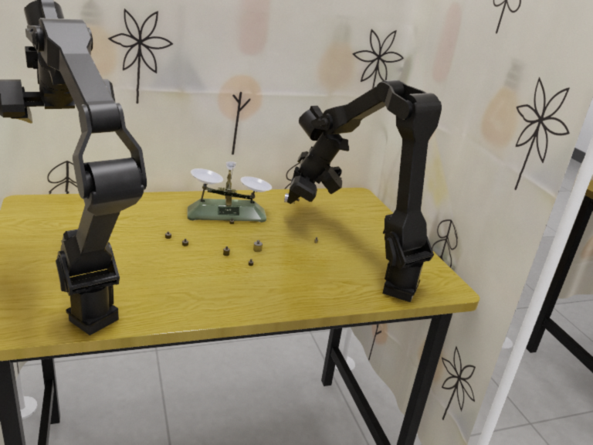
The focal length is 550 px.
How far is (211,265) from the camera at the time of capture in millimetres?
1201

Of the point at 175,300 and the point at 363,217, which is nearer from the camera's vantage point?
the point at 175,300

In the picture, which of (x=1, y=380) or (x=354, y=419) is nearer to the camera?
(x=1, y=380)

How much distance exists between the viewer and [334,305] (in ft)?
3.676

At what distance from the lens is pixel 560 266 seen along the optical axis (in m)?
2.088

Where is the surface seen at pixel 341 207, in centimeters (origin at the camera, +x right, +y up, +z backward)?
(12.6, 4.2, -154.0)

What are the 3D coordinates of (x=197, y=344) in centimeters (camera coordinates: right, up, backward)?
(-37.2, -45.6, -207.6)

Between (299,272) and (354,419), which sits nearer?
(299,272)

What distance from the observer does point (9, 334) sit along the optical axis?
93.7 centimetres

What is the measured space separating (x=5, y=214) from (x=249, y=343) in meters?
1.075

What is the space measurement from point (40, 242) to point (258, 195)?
0.576 m

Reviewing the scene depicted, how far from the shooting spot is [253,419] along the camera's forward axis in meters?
1.788

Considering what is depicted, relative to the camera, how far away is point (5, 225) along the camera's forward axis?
1.248 m

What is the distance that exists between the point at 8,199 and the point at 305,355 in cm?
117.9

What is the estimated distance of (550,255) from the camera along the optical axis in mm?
1057

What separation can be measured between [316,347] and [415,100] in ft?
4.356

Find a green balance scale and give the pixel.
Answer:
(195,211)

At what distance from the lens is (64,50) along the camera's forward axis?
2.533 ft
